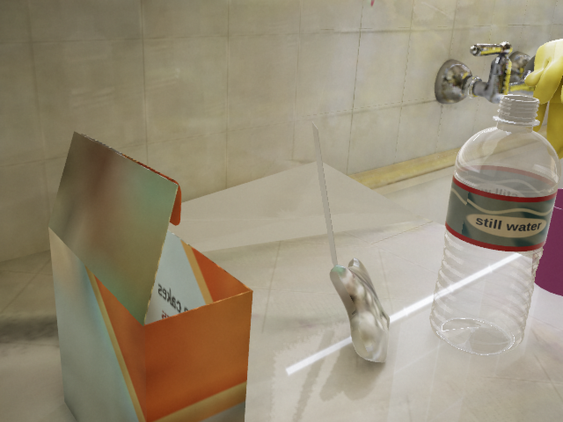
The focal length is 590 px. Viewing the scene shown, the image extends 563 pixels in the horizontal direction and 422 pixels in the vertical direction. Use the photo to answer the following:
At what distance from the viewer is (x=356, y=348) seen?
0.426 metres

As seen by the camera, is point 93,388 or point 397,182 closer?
point 93,388

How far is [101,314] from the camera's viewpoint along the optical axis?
0.291 metres

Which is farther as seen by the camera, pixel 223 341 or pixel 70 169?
pixel 70 169

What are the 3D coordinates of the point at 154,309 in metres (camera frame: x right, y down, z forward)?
(-0.081, 0.063, 0.379)

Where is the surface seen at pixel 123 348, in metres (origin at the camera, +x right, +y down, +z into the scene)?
(-0.073, 0.064, 0.275)

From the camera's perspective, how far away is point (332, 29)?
0.759 m

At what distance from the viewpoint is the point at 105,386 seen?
0.310 meters

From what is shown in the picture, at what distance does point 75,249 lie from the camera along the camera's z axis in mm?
306

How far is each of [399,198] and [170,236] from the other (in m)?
0.638

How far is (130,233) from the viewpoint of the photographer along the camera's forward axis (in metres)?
0.269

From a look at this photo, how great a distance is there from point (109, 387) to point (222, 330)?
2.94 inches

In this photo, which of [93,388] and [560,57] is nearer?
[93,388]

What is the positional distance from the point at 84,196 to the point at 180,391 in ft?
0.373

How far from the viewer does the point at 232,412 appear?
0.303m

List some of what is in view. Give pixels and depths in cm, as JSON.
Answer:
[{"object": "water bottle", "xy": [498, 211], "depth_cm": 40.8}, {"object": "faucet handle", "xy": [493, 48], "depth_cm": 85.7}]

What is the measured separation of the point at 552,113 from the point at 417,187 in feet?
0.760

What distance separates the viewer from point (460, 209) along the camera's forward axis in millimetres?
429
